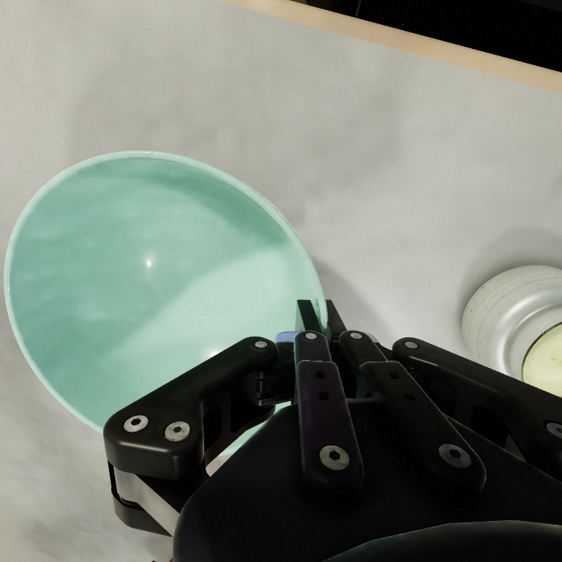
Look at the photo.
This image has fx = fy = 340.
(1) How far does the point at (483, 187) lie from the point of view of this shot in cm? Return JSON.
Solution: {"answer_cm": 21.5}
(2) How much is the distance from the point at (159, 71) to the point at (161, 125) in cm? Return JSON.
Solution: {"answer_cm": 3.2}
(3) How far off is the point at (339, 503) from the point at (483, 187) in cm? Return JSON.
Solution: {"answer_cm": 21.6}
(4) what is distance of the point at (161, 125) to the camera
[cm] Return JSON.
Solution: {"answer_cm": 22.8}
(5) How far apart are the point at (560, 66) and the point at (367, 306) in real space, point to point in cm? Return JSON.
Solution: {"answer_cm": 32.9}
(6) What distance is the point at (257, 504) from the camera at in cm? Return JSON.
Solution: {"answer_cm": 6.5}
